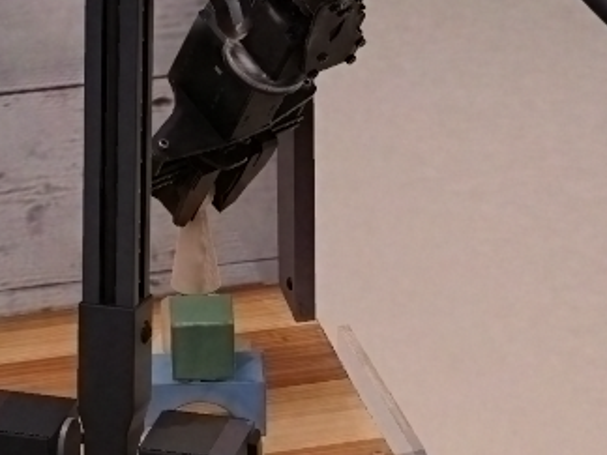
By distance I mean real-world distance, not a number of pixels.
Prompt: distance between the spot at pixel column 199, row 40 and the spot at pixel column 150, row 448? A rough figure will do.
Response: Roughly 0.3 m in a straight line.

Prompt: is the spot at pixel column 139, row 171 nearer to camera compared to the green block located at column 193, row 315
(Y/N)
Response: Y.

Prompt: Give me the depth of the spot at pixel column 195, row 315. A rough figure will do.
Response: Close to 1.5 m.

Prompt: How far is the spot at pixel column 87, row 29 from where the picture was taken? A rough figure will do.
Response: 1.2 m, roughly.

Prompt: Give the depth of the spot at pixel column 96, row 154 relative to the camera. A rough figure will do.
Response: Maybe 1.2 m.

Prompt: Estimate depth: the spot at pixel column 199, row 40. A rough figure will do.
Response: About 1.5 m.

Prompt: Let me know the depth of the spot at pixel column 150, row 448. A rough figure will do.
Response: Around 1.2 m.

